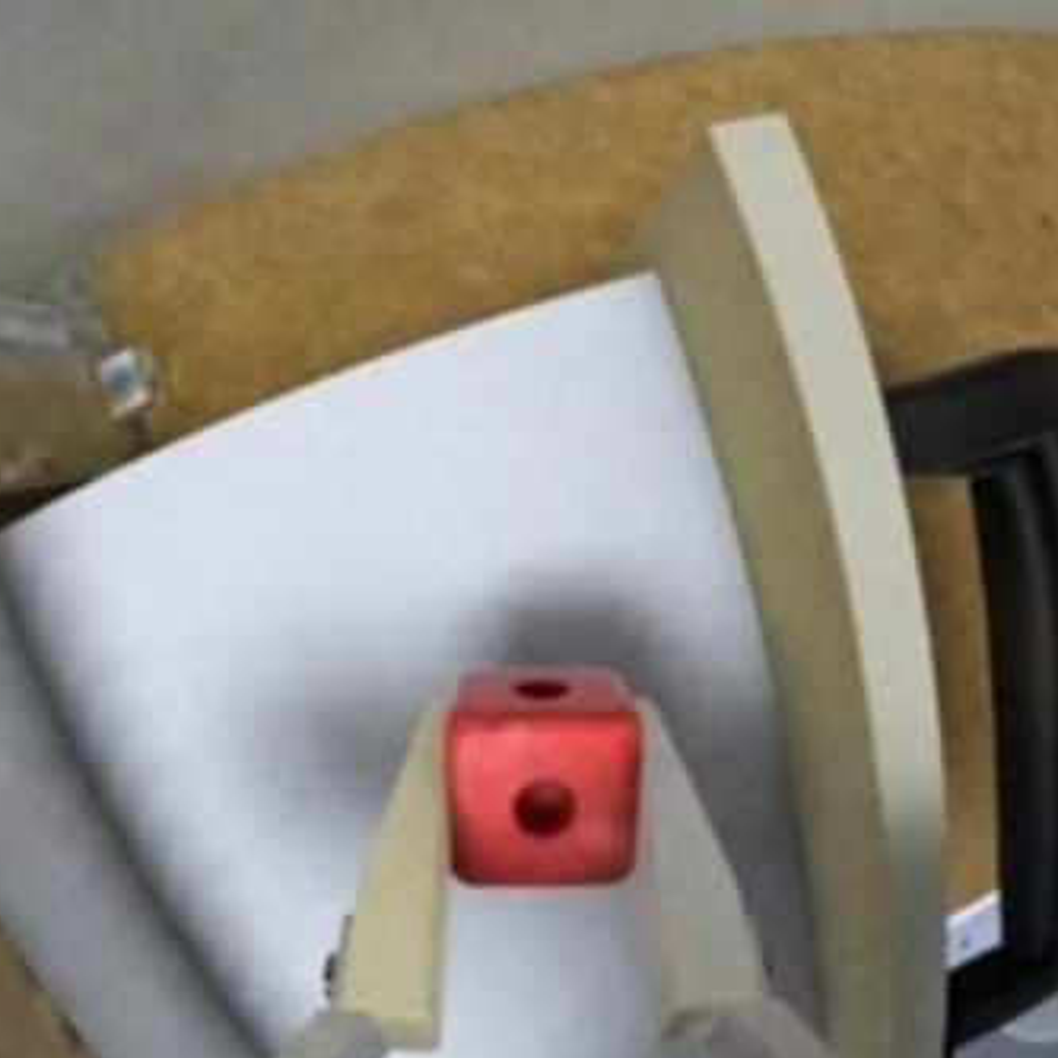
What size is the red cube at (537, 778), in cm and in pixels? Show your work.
Actual size ≈ 3.4 cm
Opposite edges: (448, 778), (640, 778)
Size in pixels = 640 - 448 = 192 px
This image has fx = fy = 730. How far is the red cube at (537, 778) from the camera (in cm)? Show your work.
Depth = focal length × actual size / size in pixels = 730 × 3.4 / 192 = 12.9 cm
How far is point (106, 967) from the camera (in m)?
0.183
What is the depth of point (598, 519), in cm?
19.1
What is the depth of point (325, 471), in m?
0.187
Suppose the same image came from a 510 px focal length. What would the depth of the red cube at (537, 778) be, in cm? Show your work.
Depth = focal length × actual size / size in pixels = 510 × 3.4 / 192 = 9.0 cm
